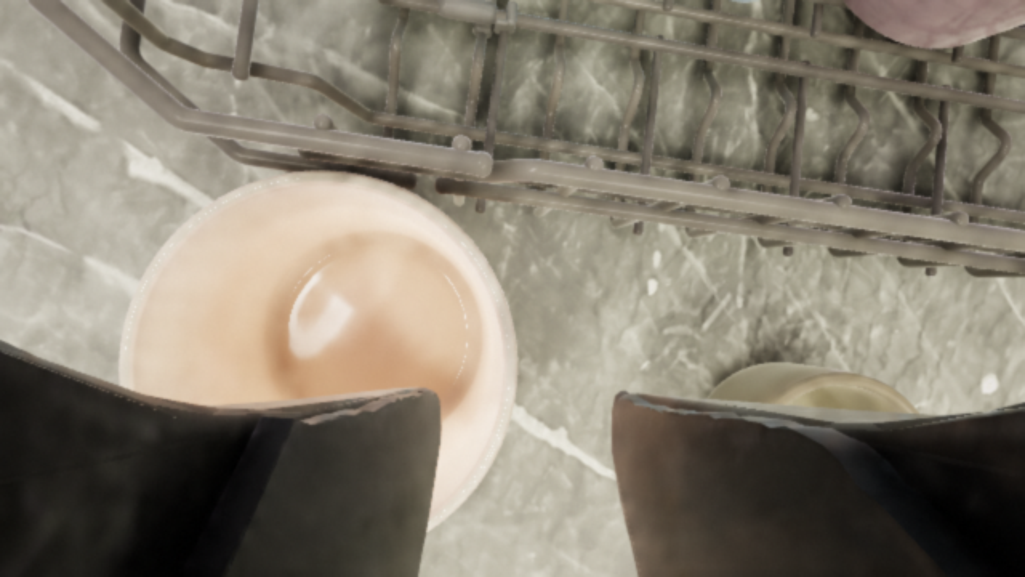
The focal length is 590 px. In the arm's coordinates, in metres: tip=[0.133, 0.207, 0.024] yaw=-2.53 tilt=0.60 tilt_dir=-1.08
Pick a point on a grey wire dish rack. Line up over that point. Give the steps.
Grey wire dish rack: pixel (399, 165)
Going straight down, the gripper lands at: (509, 353)
Error right in the picture ≈ -0.025 m
Error up in the picture ≈ 0.043 m
Picture right, in the arm's axes = (cos(yaw), sin(yaw)) = (cos(-2.53), sin(-2.53)) = (-0.819, -0.574)
Picture up, in the arm's axes = (-sin(yaw), cos(yaw)) = (0.574, -0.819)
Move = error right × picture right + error up × picture up = -0.025 × (-0.819, -0.574) + 0.043 × (0.574, -0.819) = (0.045, -0.021) m
Goal = tip + move = (0.133, 0.207) + (0.045, -0.021) = (0.178, 0.186) m
Length of the move = √(0.045² + (-0.021)²) = 0.050 m
Already lined up (within 0.02 m)? 0.050 ≥ 0.02, so no
